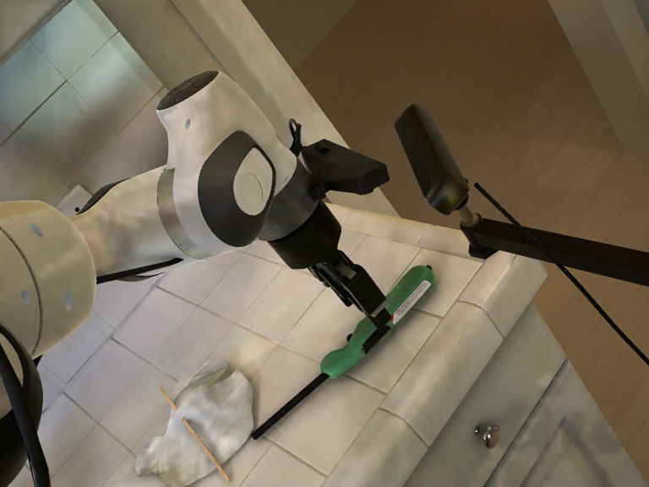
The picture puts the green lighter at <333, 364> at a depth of 96.2 cm.
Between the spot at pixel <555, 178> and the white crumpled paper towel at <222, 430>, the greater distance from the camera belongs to the spot at pixel <555, 178>.
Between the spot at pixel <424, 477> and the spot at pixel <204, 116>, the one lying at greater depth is the spot at pixel <424, 477>.
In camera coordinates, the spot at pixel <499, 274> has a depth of 94.0 cm.
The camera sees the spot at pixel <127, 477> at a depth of 106.1 cm.
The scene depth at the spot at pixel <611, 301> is 202.4 cm.
